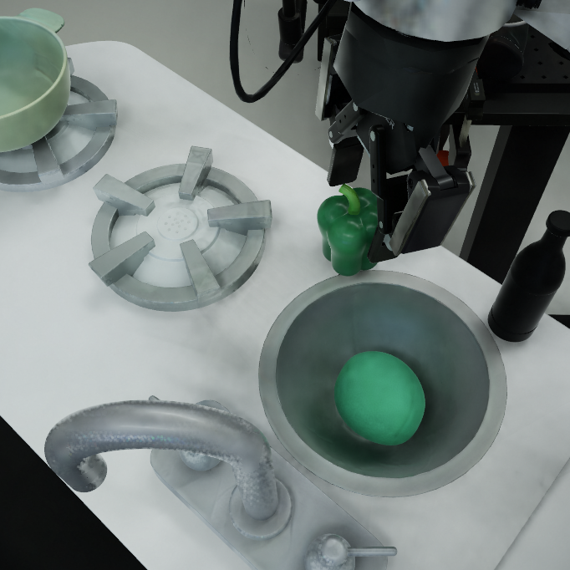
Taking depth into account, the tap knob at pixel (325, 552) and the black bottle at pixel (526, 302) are 199 mm apart.
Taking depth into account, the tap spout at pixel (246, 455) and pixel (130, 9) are 2140 mm apart.
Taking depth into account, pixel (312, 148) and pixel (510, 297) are 1411 mm apart.
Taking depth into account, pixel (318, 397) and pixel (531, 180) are 625 mm apart.
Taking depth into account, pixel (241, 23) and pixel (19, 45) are 1659 mm apart.
